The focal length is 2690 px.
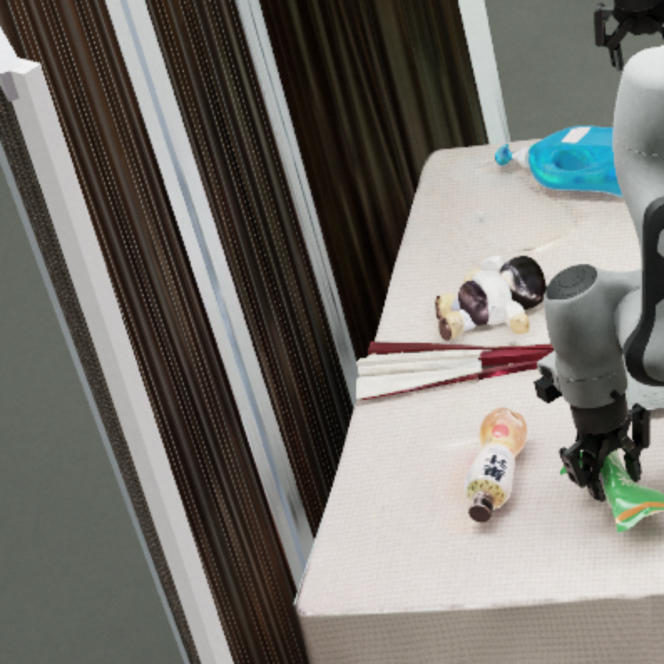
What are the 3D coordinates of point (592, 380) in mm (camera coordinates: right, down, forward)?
(336, 62, 3453)

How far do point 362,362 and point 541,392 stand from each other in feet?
1.643

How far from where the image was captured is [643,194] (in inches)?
129.49

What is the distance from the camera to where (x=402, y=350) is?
4.025 metres

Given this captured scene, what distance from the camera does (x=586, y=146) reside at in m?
4.291

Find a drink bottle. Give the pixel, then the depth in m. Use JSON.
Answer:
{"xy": [499, 432], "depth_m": 3.723}

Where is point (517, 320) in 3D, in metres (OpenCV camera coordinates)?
(0.277, -0.018, 4.003)

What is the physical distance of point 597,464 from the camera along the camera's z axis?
354.5cm

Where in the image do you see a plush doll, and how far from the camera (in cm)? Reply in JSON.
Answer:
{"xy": [480, 305], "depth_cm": 402.5}

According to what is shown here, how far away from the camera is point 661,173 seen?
328.0 centimetres

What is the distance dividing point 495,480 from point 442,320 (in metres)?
0.458

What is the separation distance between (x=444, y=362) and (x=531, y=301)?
17.6 cm

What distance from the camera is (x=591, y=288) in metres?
3.393

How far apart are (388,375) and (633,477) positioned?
1.682ft

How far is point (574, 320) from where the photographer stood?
3.404m

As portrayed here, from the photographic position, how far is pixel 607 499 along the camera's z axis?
3538 millimetres
